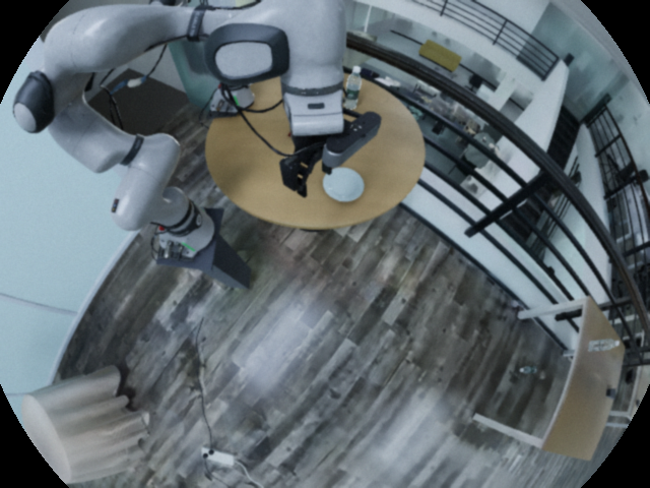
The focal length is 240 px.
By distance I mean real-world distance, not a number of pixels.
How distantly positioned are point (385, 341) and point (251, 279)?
0.955 metres

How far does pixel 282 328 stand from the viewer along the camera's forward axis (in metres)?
1.435

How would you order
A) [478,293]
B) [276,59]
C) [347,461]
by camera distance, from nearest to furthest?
[276,59]
[347,461]
[478,293]

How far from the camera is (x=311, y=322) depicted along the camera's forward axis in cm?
146.0

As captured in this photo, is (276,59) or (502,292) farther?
(502,292)

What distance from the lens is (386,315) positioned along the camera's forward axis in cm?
150.3

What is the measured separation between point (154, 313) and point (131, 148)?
1455 millimetres

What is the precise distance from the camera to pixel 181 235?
64.3cm

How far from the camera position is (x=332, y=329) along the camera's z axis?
1.454 m

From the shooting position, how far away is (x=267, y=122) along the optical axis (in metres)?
0.994

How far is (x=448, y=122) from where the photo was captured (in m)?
1.074

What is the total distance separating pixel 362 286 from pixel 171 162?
4.354 feet

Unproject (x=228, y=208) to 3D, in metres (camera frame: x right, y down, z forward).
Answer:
(-0.709, -0.256, 1.675)

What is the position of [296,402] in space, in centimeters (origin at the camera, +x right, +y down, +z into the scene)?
(-17.9, 97.8, 128.5)

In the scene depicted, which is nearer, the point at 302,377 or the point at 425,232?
the point at 302,377

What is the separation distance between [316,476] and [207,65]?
197.1cm

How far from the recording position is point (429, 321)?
4.930 feet

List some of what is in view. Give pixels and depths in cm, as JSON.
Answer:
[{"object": "white plate", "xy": [345, 179], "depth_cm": 90.9}, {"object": "clear water bottle", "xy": [351, 86], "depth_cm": 92.1}]
